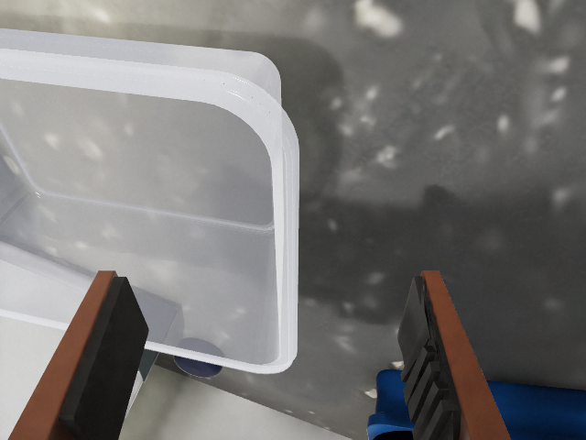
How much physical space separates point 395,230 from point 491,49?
76mm

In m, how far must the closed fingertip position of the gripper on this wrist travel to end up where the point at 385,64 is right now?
0.079

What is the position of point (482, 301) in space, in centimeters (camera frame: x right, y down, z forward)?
(8.5, 3.6, 18.9)

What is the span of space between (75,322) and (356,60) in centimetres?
10.5

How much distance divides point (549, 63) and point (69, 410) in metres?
0.144

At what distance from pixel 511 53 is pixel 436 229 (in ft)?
0.231

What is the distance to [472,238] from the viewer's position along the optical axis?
16.5cm

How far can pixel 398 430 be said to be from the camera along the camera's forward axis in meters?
0.219

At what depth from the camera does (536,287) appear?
0.175 m

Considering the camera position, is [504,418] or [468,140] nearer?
[468,140]

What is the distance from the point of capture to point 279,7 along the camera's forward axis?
12.3cm

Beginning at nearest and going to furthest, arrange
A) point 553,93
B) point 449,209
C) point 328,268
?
1. point 553,93
2. point 449,209
3. point 328,268

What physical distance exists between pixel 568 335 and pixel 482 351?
1.54 inches

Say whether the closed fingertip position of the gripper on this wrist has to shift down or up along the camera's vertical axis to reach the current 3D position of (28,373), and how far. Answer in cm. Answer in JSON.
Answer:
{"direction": "down", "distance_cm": 5.6}

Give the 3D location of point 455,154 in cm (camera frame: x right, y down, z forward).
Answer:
(5.5, -2.2, 14.2)

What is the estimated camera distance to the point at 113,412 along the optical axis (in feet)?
0.324

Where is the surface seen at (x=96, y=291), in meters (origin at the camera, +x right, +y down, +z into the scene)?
(-0.047, 0.017, 0.102)

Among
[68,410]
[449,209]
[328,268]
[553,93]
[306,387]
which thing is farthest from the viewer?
[306,387]

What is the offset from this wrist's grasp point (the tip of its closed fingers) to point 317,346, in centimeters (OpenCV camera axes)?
(2.0, 5.1, 13.2)

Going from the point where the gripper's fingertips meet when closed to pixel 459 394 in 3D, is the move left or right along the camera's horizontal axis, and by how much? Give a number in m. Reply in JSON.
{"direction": "right", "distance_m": 0.039}

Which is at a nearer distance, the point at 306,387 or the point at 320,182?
the point at 320,182

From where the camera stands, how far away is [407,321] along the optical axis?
0.366ft

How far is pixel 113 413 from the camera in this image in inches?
3.90

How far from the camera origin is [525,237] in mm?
159

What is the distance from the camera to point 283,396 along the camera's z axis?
12.02 inches

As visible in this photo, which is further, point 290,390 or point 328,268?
point 290,390

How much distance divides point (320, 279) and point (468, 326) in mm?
75
